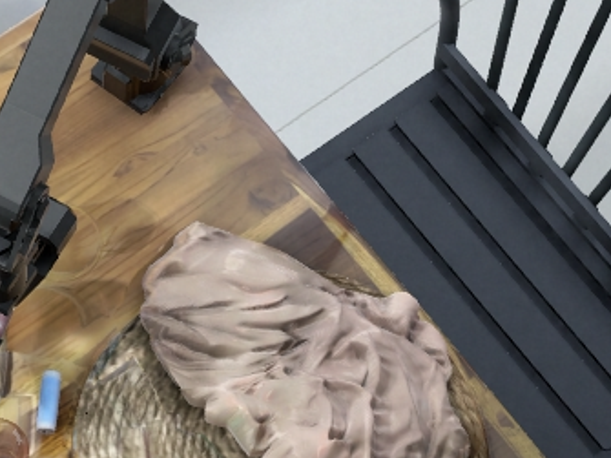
distance from camera to the dark chair seen at <544, 258> - 3.03 m
3D distance between the dark chair seen at <544, 258> and the crumpled beige cloth seen at <372, 424> - 0.53 m
camera distance point <522, 398> minus the crumpled beige cloth seen at <372, 424> - 0.42 m
